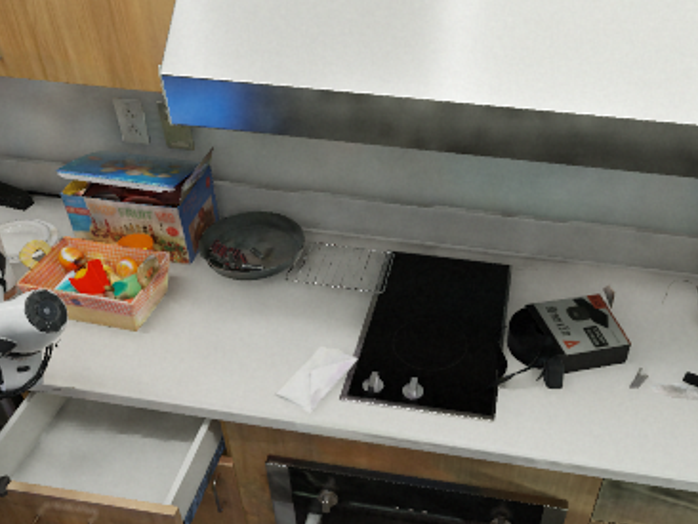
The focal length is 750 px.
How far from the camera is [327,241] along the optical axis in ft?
6.11

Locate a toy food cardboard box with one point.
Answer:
(176,220)

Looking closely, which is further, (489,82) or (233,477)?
(233,477)

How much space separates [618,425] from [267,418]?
66.3 centimetres

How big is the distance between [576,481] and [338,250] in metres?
0.79

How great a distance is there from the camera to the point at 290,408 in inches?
56.20

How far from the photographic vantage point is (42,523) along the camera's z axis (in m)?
1.41

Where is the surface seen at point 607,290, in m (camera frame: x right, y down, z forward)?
(0.557, 0.062, 1.577)

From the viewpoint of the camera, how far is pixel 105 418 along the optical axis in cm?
164.0

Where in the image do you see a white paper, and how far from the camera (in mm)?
(328,366), 1493 mm

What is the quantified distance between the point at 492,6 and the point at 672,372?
848mm

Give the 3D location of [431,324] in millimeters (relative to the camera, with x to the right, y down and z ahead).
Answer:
(179, 137, 1593)

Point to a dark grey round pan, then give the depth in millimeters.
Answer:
(287, 237), 1872 millimeters

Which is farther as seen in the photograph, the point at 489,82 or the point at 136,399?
the point at 136,399

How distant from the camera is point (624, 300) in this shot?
164.7 centimetres

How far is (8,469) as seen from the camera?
4.958 ft

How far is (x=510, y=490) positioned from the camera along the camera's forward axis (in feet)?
4.63

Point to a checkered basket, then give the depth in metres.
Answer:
[155,286], 1.640 metres

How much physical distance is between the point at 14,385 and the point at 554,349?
37.95 inches

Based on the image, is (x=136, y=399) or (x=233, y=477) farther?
(x=233, y=477)

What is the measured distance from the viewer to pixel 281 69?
105.6 cm
